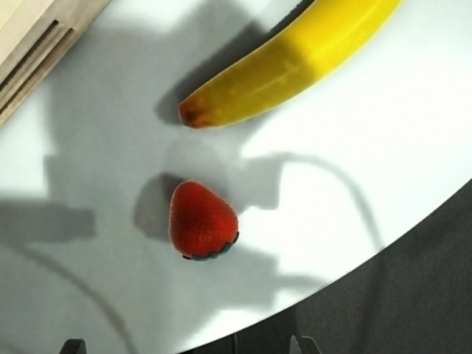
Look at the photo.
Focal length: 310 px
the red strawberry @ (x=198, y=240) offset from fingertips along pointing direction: 6.6 cm
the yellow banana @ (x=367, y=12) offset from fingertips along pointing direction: 7.0 cm
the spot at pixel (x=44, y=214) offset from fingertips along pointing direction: 10.9 cm
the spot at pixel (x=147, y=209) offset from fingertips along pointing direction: 10.9 cm
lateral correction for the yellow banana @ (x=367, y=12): Right
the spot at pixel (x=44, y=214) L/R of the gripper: Left
